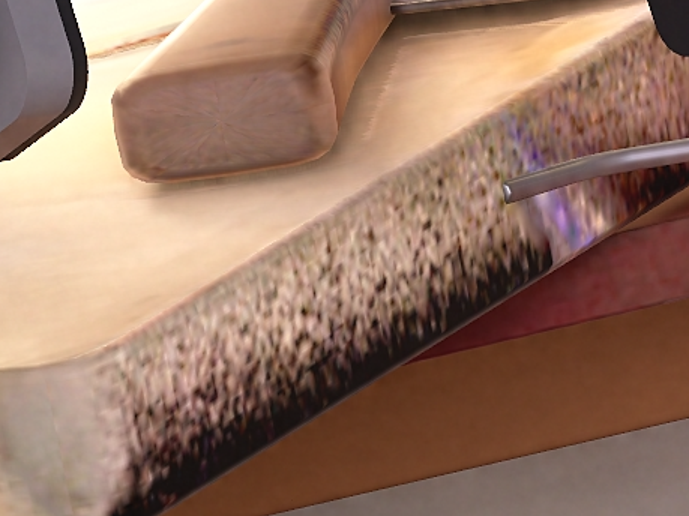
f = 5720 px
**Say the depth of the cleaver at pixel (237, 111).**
86.1 cm

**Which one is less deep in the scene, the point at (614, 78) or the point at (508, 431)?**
the point at (614, 78)

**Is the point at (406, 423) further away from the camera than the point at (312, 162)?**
yes

